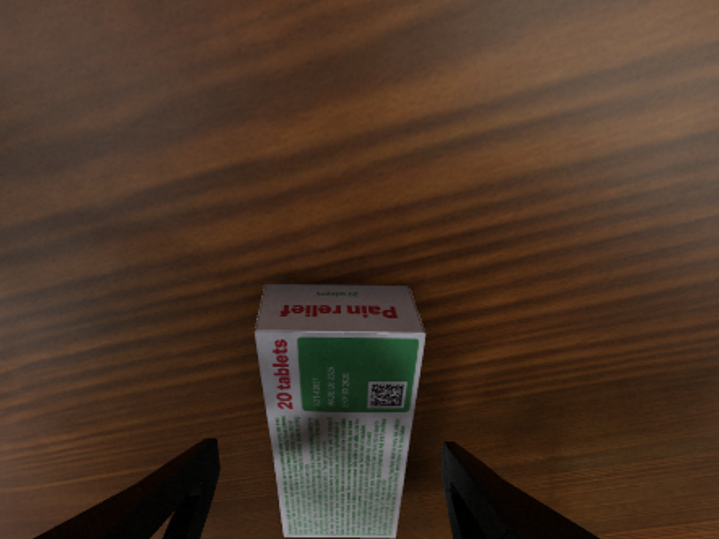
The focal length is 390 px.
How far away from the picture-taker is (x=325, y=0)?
9.0cm

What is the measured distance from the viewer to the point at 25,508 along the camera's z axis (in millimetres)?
203

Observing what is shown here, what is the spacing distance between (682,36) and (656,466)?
186mm

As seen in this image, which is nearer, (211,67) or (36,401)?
(211,67)

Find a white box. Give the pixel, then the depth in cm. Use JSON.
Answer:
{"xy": [338, 366], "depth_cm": 11.7}

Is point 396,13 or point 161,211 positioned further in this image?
point 161,211

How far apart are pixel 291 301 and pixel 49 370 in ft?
0.363

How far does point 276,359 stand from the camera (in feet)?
0.379

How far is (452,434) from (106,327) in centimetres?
14.8

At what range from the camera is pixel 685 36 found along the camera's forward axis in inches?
3.80

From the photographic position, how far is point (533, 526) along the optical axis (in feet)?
0.281

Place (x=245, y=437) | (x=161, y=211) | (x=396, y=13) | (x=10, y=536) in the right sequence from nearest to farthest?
(x=396, y=13)
(x=161, y=211)
(x=245, y=437)
(x=10, y=536)

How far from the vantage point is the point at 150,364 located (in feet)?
0.490

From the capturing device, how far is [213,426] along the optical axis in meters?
0.170

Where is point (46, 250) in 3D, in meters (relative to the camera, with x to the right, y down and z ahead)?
(-0.103, -0.006, 0.122)

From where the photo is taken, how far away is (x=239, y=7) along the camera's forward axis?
0.293 ft

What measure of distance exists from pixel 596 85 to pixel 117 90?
12.4 cm

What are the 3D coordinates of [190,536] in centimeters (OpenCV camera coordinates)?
(-5.2, 8.2, 11.8)
